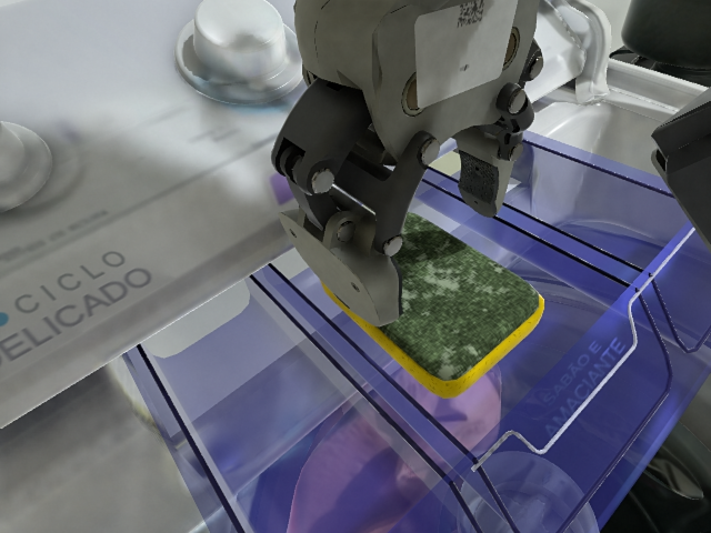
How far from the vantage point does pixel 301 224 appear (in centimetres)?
15.5

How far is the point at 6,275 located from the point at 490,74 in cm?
19.2

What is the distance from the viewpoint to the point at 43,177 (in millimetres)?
181

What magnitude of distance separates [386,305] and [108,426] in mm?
129

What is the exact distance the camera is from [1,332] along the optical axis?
0.521 ft

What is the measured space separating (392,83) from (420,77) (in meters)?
0.01

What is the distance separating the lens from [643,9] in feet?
1.61

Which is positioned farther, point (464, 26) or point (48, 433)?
point (48, 433)

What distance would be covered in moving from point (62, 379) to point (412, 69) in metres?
0.17

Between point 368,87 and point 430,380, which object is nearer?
point 368,87

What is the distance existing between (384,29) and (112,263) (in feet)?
0.47

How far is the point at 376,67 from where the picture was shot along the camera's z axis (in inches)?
4.26

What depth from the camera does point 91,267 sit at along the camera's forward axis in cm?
17.3

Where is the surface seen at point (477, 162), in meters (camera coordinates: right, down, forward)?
(0.056, -0.047, 0.194)

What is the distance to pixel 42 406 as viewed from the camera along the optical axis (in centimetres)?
18.7

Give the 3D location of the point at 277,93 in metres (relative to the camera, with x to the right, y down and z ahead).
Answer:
(-0.041, -0.091, 0.223)

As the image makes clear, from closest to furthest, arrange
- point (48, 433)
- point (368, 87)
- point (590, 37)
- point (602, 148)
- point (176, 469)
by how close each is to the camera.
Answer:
point (368, 87)
point (48, 433)
point (176, 469)
point (590, 37)
point (602, 148)

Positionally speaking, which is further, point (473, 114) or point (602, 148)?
point (602, 148)

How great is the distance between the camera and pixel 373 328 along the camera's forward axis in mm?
205

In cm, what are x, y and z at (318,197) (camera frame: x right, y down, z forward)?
(-1.2, -2.2, 13.5)

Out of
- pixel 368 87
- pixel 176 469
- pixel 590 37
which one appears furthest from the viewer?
pixel 590 37

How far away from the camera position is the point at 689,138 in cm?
7.7

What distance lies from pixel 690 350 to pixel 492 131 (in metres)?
0.14
